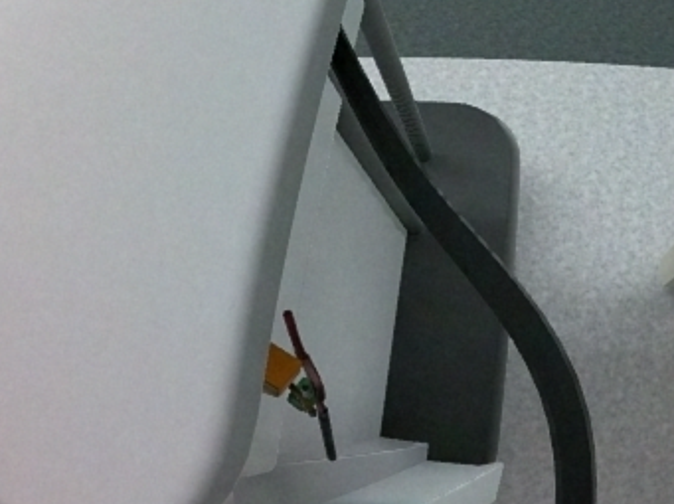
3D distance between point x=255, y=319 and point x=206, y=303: 7 millimeters
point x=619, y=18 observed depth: 906 millimeters
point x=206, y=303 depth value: 70 millimeters
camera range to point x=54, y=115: 92 millimeters
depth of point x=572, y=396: 66 millimeters
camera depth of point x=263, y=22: 82 millimeters
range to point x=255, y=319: 72 millimeters
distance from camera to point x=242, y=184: 73 millimeters
